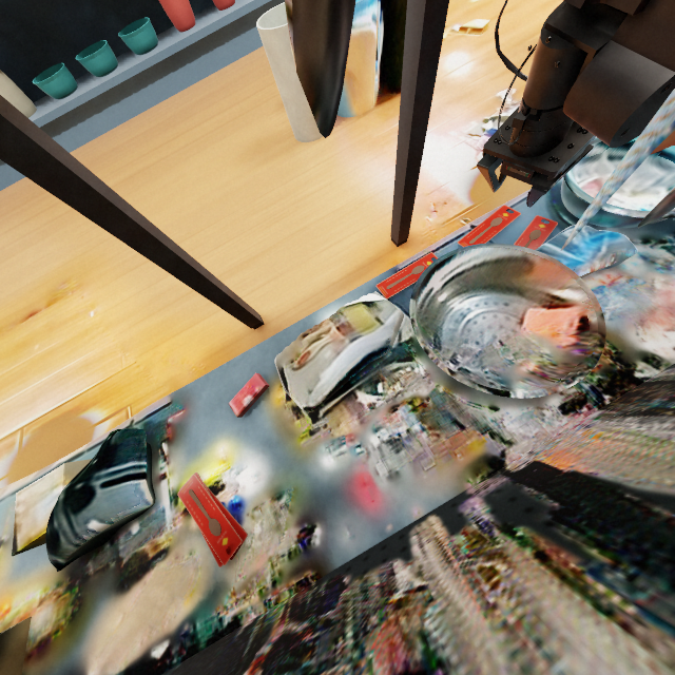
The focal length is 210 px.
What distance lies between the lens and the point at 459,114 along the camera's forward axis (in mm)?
888

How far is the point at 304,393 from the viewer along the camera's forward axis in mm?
395

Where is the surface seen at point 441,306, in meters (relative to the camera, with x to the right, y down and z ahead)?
(0.211, -0.063, 0.425)

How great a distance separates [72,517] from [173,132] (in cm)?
194.4

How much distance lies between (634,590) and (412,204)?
0.700 m

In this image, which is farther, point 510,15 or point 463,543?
point 510,15

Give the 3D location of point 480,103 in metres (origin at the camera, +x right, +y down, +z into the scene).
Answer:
(0.605, -0.989, 0.887)

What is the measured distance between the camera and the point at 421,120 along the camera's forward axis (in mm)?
414

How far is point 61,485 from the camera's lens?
0.387 metres

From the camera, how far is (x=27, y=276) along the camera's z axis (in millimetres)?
1055

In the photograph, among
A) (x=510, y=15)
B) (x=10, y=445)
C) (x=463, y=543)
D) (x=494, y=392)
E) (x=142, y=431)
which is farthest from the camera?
(x=510, y=15)

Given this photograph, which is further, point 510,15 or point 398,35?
point 510,15

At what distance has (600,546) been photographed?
0.521ft

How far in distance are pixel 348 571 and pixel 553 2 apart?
2.387 m

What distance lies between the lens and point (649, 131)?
0.100 meters

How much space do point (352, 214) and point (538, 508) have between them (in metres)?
0.888

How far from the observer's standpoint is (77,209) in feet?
0.950
